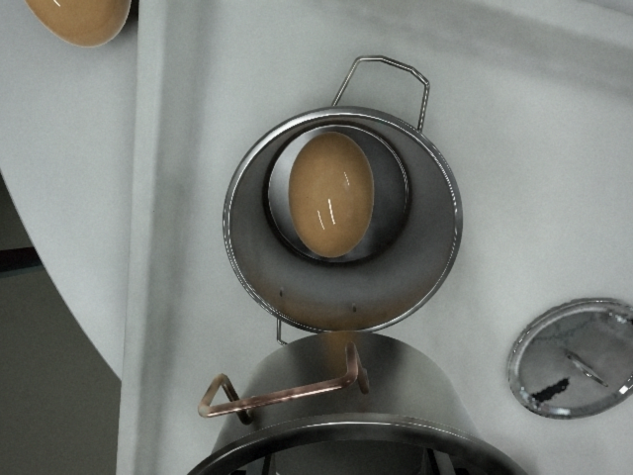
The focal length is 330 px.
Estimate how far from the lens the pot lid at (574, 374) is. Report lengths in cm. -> Maybe 23.0 centimeters.
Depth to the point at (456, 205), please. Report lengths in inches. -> Estimated at 5.0 inches.
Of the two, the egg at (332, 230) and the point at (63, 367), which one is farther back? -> Farther: the point at (63, 367)
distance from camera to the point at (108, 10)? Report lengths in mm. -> The camera is 148 millimeters from the point at (108, 10).
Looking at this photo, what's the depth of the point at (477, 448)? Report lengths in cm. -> 6.9 centimeters or so.
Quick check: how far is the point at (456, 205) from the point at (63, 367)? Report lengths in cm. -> Best guess: 145.9 centimeters.
